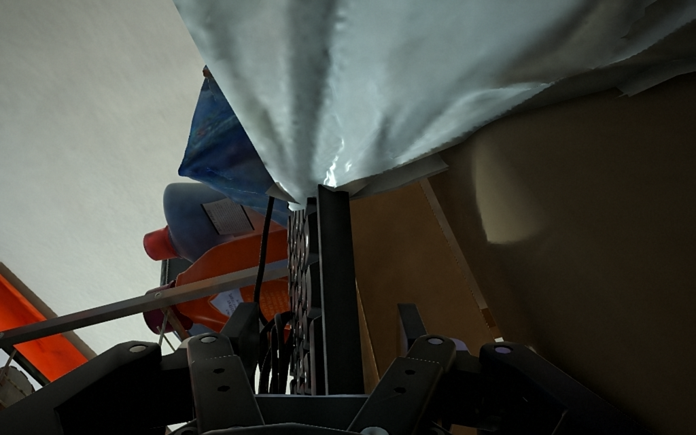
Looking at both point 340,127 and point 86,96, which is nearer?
point 340,127

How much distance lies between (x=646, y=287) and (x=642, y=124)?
0.073m

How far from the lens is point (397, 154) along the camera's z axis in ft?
0.627

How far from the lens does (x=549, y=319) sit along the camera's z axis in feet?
0.439

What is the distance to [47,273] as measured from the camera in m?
0.977

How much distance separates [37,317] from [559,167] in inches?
45.68

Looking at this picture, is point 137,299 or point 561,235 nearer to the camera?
point 561,235

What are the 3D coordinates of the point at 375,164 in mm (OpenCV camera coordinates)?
(11, -22, 197)

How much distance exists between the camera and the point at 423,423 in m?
0.100

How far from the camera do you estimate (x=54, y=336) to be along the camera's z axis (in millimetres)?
1076

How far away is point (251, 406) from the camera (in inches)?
3.85

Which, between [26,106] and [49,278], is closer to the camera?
[26,106]

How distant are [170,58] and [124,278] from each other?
1.649 ft

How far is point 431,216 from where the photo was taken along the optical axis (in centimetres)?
39.2

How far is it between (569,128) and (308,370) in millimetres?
139

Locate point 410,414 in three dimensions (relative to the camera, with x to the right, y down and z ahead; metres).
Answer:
(0.012, 0.039, 0.095)

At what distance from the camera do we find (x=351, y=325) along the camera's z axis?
18.5 cm
